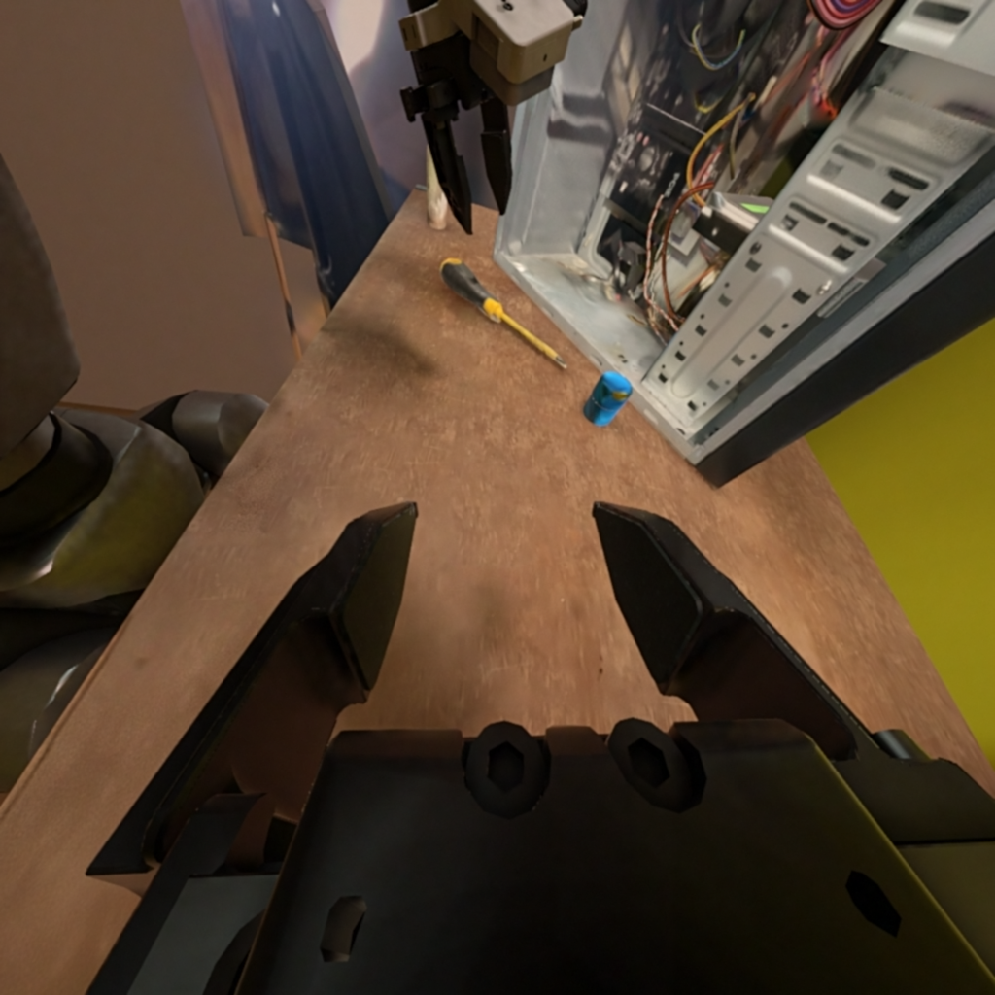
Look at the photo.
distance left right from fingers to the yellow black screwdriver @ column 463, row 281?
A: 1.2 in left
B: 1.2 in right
A: 1.2 in left
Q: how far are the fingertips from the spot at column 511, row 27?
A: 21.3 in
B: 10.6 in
B: 10.6 in
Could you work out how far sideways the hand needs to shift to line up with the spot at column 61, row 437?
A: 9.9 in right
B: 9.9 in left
B: 9.9 in left
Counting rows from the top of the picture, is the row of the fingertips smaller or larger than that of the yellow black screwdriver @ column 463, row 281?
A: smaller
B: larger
B: larger
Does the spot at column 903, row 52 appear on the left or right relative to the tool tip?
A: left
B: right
B: right
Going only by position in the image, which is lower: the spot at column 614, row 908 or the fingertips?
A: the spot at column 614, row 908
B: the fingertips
A: the spot at column 614, row 908
